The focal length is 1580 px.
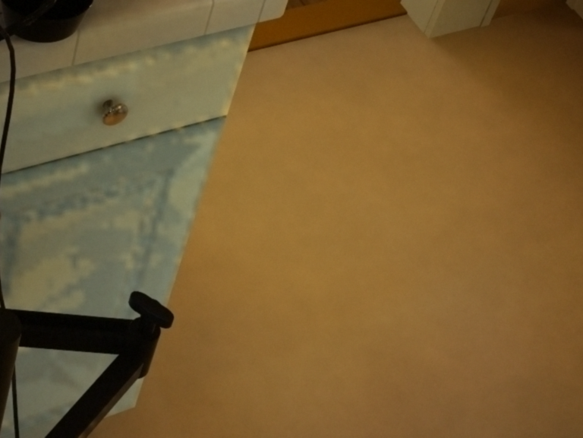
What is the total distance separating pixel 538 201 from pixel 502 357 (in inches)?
15.46

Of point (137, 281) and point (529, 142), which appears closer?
point (137, 281)

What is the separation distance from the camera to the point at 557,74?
10.416 ft

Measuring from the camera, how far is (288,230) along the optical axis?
106.81 inches

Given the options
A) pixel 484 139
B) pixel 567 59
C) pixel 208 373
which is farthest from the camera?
pixel 567 59

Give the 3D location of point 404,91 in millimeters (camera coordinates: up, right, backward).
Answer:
(243, 216, -3023)

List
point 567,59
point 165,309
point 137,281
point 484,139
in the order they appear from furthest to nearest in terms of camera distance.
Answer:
point 567,59 → point 484,139 → point 137,281 → point 165,309

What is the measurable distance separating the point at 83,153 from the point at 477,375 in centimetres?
106.7

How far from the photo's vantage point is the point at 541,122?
3.06 metres

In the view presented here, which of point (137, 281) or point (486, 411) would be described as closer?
point (137, 281)

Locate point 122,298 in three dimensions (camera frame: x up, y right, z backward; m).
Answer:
(-0.102, -0.217, -2.029)

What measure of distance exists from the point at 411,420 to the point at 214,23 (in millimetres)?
1030

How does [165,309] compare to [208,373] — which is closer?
[165,309]

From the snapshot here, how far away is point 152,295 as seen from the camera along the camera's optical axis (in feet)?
6.74

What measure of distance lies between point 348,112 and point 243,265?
1.490 feet

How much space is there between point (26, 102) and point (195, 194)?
1.168ft

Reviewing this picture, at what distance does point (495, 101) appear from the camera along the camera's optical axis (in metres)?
3.07

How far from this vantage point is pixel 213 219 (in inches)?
105.76

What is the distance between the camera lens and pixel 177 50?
5.544 ft

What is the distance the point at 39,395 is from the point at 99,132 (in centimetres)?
51.2

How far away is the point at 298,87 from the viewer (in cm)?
295.5

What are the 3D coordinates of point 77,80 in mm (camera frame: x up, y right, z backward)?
(143, -222, -1636)

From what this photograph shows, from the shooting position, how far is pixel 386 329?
262.3cm
